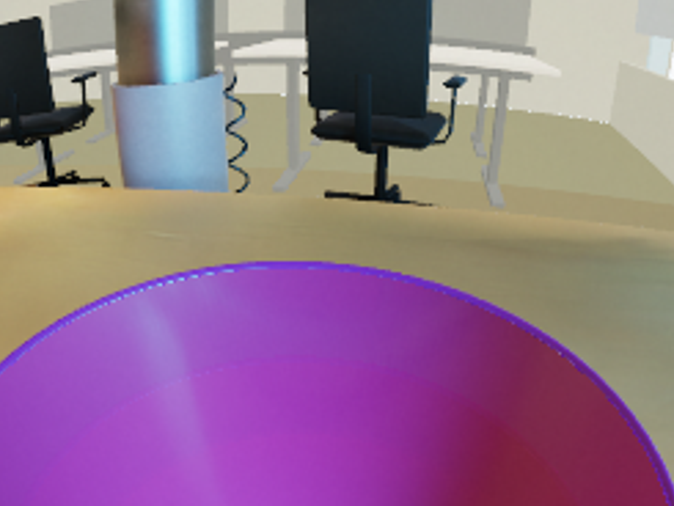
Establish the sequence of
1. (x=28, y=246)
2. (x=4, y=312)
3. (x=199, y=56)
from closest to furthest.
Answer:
1. (x=4, y=312)
2. (x=28, y=246)
3. (x=199, y=56)

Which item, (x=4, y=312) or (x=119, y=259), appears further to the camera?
(x=119, y=259)

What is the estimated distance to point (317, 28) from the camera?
5.288 feet

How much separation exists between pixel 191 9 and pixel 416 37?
1.13 meters

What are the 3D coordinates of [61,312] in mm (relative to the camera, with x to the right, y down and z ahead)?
(-210, 42, 344)

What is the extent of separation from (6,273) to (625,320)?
1.713 ft

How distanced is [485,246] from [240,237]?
0.722ft

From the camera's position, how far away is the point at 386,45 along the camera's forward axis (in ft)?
5.14

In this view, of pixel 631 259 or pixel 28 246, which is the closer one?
pixel 631 259

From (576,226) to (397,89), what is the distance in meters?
1.28

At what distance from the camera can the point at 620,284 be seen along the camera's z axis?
1.228 feet

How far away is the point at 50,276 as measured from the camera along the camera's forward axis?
39.0cm

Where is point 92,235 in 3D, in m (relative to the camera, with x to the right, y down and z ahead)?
(-0.243, -0.019, 0.460)

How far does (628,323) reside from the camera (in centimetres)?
32.5

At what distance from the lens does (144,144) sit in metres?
0.60

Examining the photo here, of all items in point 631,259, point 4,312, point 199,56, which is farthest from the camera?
point 199,56

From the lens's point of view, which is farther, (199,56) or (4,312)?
(199,56)

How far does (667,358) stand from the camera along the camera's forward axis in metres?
0.29

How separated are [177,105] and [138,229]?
0.20 m

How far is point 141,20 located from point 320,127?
136.4cm

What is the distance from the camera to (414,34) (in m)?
1.51

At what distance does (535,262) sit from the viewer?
408 mm

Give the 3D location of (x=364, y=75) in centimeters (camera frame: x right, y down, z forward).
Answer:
(8.3, -60.5, 164.6)
